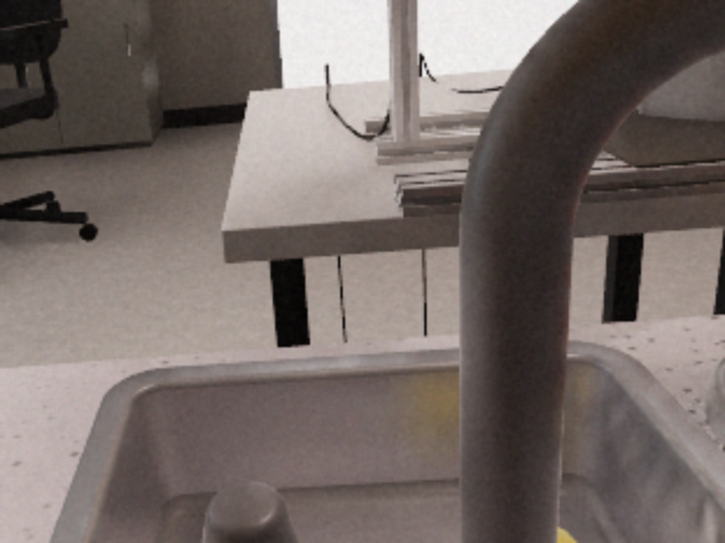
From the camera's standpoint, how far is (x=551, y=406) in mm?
142

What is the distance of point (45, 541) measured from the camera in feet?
0.922

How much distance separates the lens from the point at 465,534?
0.158 meters

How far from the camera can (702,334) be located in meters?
0.427

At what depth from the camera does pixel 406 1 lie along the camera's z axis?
1.881ft

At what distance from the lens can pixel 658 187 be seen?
515mm

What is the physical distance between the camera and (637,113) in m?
0.644

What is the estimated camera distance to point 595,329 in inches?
17.06
